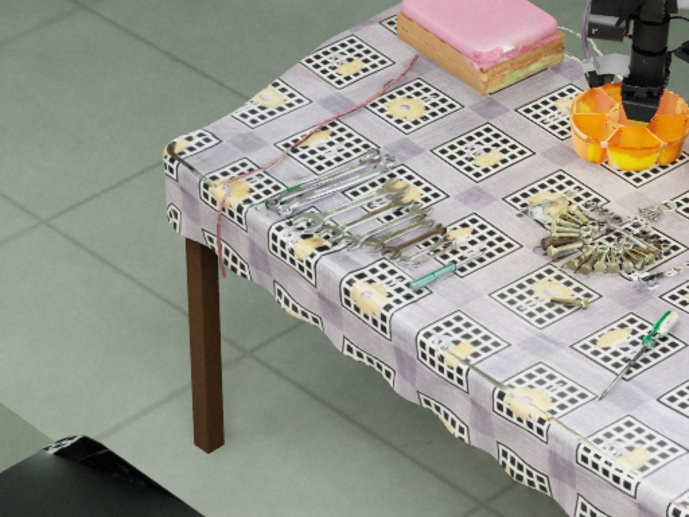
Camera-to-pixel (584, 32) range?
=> 14.4 feet
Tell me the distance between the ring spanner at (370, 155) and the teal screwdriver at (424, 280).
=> 1.1 feet
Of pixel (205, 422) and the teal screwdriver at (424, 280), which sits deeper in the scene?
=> Pixel (205, 422)
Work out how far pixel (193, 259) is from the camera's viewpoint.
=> 15.1 feet
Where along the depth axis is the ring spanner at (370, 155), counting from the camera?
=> 14.6 feet
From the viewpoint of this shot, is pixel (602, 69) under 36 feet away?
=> Yes
